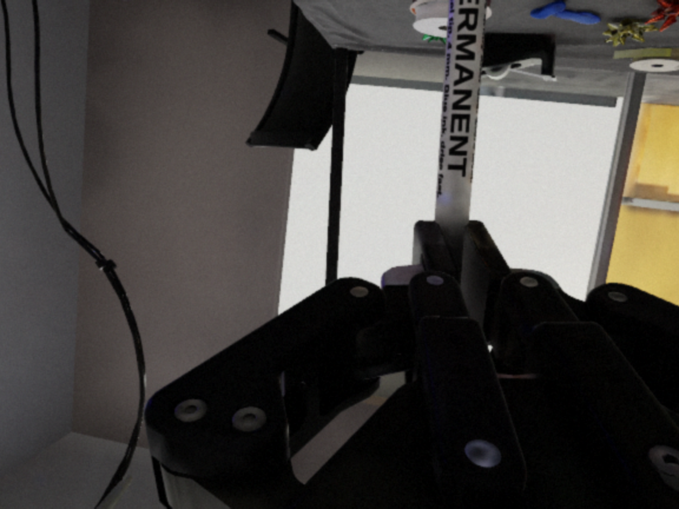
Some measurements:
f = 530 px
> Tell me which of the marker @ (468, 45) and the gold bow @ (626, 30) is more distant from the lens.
The gold bow.
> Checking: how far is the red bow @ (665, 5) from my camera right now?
Approx. 0.63 m.
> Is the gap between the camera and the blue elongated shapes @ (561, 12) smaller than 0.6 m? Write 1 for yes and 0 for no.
0
